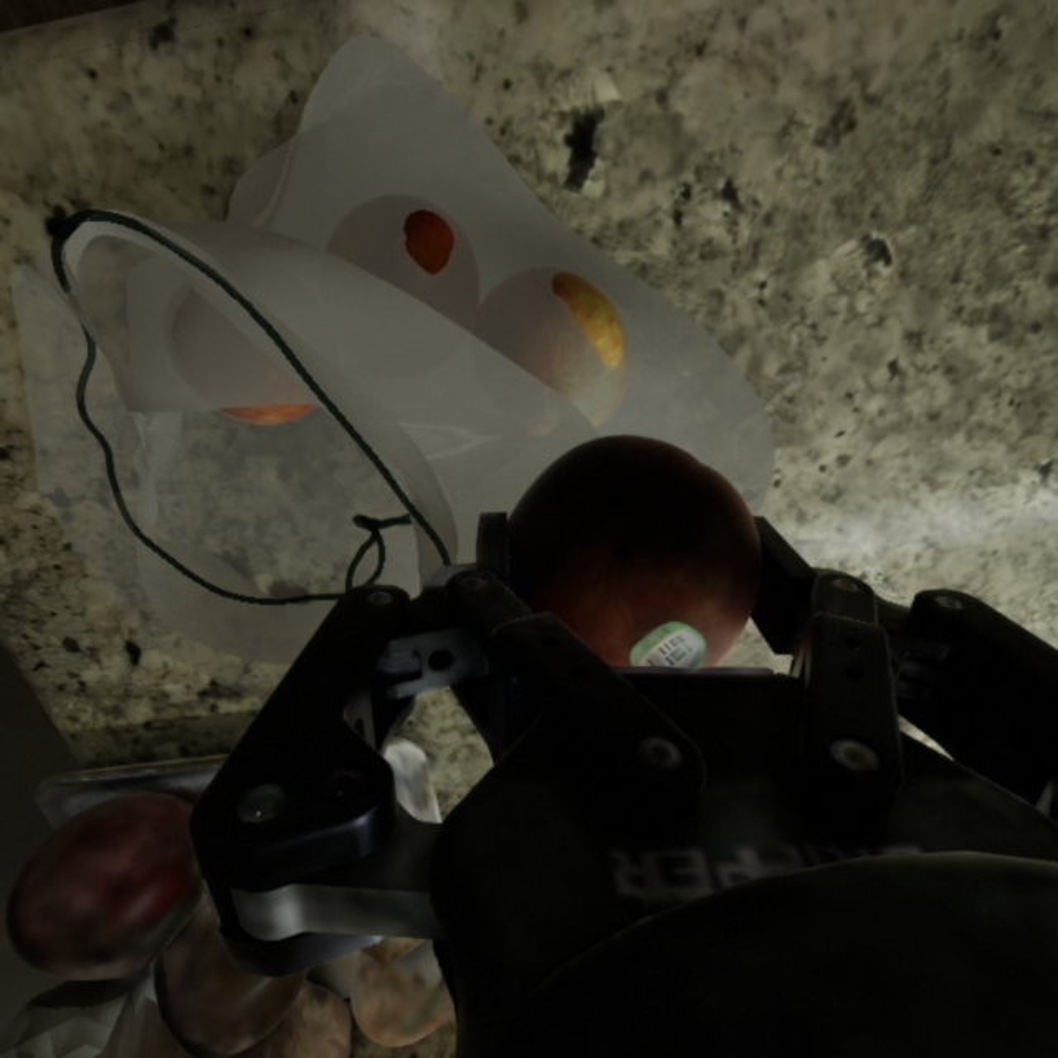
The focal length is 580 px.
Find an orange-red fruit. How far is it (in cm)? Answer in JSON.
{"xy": [422, 243], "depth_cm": 21.3}
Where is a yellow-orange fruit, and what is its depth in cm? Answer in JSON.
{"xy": [607, 336], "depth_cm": 23.1}
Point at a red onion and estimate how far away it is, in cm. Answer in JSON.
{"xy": [111, 855], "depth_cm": 32.3}
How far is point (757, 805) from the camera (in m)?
0.075
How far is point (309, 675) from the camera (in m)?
0.093
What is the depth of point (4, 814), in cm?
77.1
